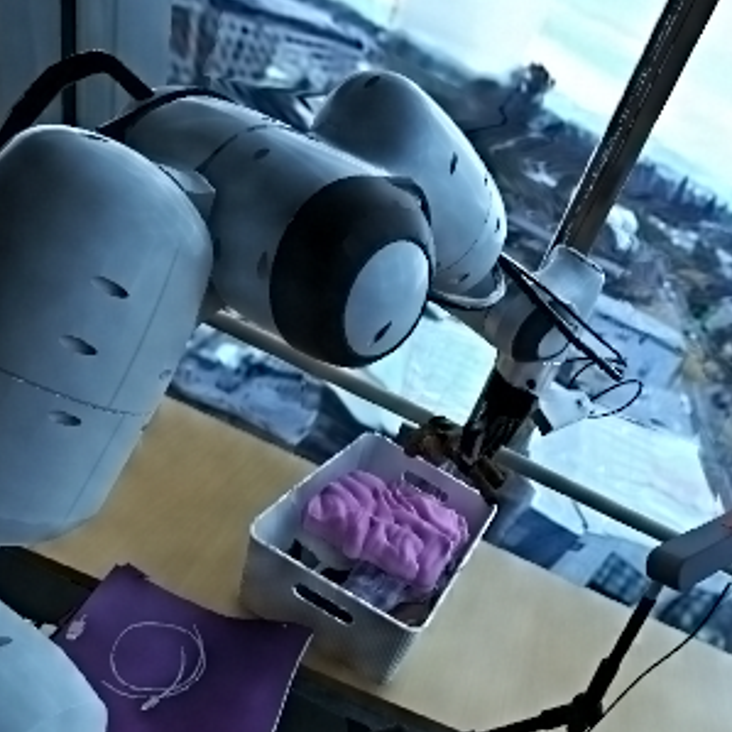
Seen from the camera, pixel x=383, y=282 lies at a depth of 0.335 metres.
The depth at the purple sheet @ x=219, y=703 is 0.697 metres.
The depth of the pink cloth @ x=375, y=507 is 0.982 metres.
